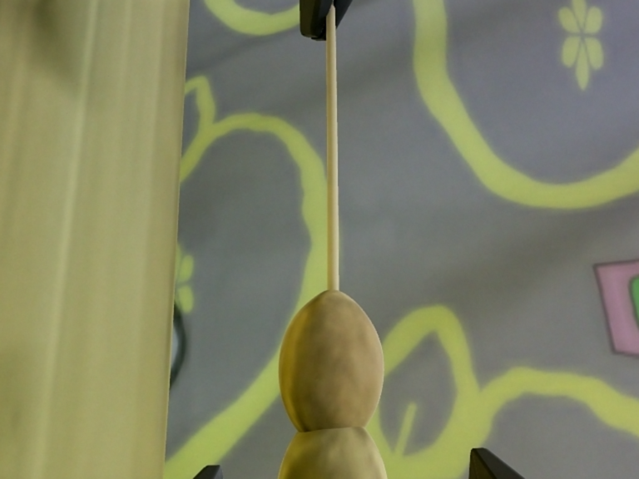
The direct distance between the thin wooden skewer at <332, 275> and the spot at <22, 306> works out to 11 centimeters.
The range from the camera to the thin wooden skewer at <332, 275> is 14 centimeters.
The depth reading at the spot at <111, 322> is 23 centimeters.
